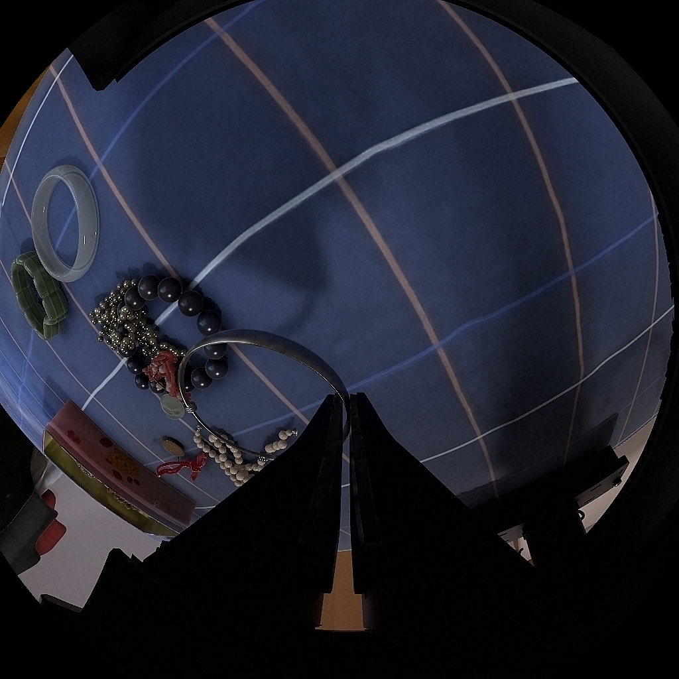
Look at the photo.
From the tips of the fingers, how far forward along the approach axis is the white jade bangle at column 61, row 270 in centimetres? Format: JSON
Answer: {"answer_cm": 3.9}
Along the line the hand is pointing, how far ahead of the fingertips does the metal tin box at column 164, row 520 lie in centimetres? Format: JSON
Answer: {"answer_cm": 0.6}
In this wrist-cam shot, should you move up or down to point straight at the green jade bracelet at column 59, row 307? Format: JSON
Answer: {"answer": "up"}
